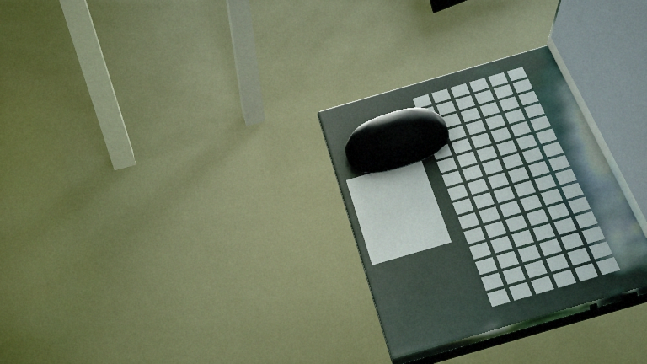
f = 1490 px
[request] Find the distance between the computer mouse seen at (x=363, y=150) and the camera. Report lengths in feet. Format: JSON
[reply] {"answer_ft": 4}
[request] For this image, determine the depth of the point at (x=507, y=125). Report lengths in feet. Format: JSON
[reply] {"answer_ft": 4}
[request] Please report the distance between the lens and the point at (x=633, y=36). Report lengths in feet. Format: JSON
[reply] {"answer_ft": 4}
